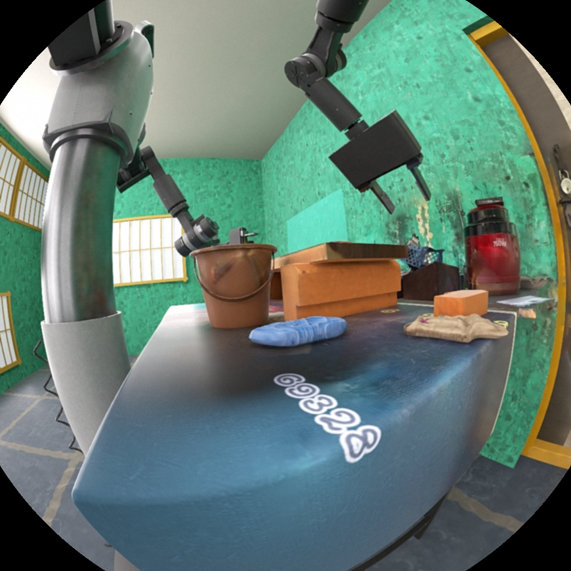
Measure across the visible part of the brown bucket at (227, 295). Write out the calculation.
True size: about 14.6 cm
Edge pixels: (232, 244), (240, 328)
Apparent size = sqrt((240 - 232)^2 + (328 - 244)^2) = 84 px
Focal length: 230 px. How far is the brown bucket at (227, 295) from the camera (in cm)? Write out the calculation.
Distance = focal length * true size / apparent size = 230 * 14.6 / 84 = 40.0 cm
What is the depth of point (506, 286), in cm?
43.8
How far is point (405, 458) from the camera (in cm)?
11.6
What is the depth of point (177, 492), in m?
0.06
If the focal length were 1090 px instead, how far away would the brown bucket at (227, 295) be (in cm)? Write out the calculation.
Distance = focal length * true size / apparent size = 1090 * 14.6 / 84 = 189.5 cm
